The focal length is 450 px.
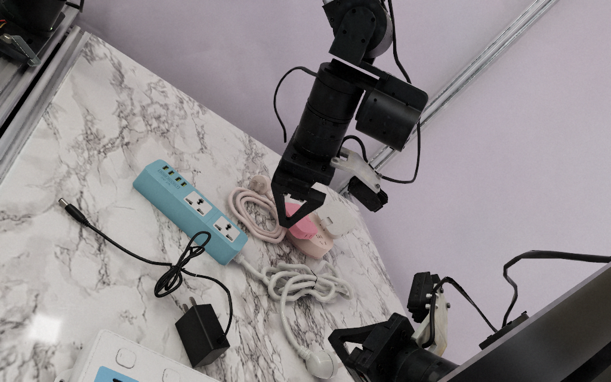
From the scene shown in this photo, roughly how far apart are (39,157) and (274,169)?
19.60 inches

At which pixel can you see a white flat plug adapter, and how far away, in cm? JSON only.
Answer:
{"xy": [332, 220], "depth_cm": 81.2}

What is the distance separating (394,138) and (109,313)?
0.333 m

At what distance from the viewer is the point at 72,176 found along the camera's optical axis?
50.6 centimetres

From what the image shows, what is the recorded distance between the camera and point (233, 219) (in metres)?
0.678

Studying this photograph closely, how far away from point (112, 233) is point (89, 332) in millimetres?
127

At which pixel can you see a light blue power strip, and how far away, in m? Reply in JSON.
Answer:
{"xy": [200, 210], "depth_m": 0.579}

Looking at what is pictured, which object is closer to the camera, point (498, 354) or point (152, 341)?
point (498, 354)

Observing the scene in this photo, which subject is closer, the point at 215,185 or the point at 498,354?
the point at 498,354

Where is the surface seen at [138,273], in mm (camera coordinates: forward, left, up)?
(473, 176, -86)

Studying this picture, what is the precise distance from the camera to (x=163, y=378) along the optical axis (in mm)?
368

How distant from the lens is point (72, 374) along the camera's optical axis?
0.344 m

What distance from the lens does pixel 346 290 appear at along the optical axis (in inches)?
28.16

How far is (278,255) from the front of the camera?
0.697 meters

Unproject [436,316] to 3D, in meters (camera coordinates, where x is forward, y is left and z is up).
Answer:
(0.437, -0.127, -0.122)

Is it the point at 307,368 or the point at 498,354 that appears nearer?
the point at 498,354

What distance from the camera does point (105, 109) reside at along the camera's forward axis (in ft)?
2.126

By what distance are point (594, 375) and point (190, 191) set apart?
0.549 meters

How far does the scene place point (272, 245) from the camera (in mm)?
709

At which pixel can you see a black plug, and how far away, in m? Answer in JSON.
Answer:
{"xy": [205, 336], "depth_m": 0.429}
